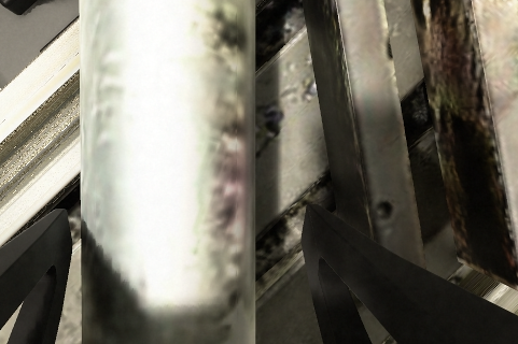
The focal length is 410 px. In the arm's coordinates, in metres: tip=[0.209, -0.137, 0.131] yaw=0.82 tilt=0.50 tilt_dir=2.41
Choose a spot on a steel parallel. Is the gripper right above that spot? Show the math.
Steel parallel: pixel (485, 16)
Going straight down, the gripper lands at: (188, 202)
Error right in the image ~ 0.089 m
Error up in the image ~ 0.060 m
Image right, in the arm's axes = (cos(yaw), sin(yaw)) = (cos(0.82), sin(0.82)) = (0.682, 0.731)
Image up, in the arm's axes = (-sin(yaw), cos(yaw)) = (-0.731, 0.682)
Move = error right * image right + error up * image up = 0.089 * (0.682, 0.731) + 0.060 * (-0.731, 0.682) = (0.017, 0.106) m
Target = tip + move = (0.209, -0.137) + (0.017, 0.106) = (0.226, -0.031) m
Length of the move = sqrt(0.017**2 + 0.106**2) = 0.107 m
Lined up (within 0.02 m)? 0.107 >= 0.02, so no
